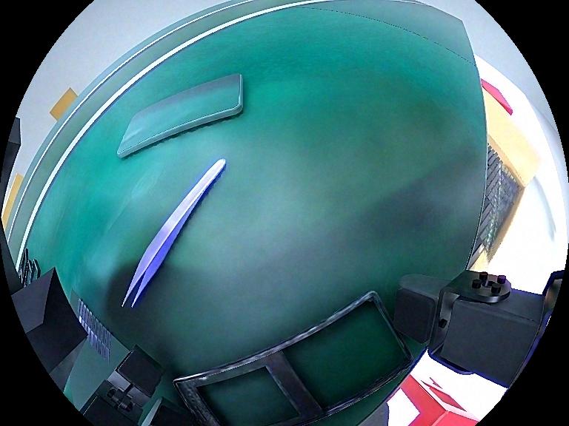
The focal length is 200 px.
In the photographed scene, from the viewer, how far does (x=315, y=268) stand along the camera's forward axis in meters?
0.099

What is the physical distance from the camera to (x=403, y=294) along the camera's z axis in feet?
0.222

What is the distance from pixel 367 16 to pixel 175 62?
48.4cm

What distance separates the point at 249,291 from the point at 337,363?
6.1 cm

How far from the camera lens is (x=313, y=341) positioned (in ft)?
0.277

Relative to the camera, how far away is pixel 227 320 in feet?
0.304

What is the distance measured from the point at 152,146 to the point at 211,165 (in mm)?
84

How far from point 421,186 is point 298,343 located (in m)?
0.122

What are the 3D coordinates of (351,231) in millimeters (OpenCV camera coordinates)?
(37, 10, 104)

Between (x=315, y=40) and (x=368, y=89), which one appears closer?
(x=368, y=89)

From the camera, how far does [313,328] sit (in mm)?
80

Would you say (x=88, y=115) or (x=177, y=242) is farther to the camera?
(x=88, y=115)

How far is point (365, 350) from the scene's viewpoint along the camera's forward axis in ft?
0.259

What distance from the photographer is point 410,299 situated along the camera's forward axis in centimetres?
6.4

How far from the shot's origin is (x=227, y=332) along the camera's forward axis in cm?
9.0

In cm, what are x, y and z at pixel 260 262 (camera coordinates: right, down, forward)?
(-1.3, 2.7, 10.3)
